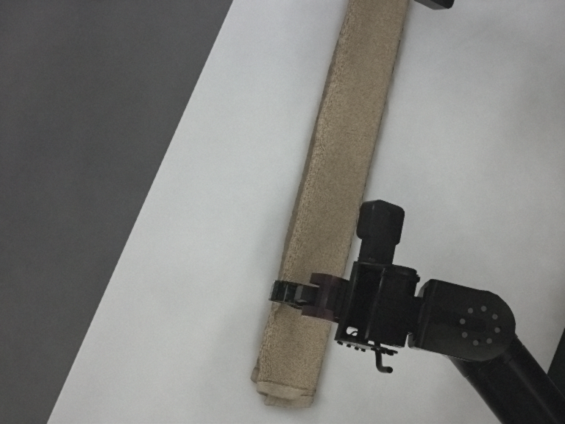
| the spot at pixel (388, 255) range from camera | 1.33 meters |
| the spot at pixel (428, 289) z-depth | 1.21 meters |
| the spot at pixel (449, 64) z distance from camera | 1.58 meters |
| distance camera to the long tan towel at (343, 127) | 1.55 meters |
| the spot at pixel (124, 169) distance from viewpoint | 2.40 meters |
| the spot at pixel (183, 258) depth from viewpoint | 1.56 meters |
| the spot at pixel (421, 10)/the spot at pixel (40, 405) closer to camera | The spot at pixel (421, 10) |
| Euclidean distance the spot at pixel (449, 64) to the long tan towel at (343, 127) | 0.18 meters |
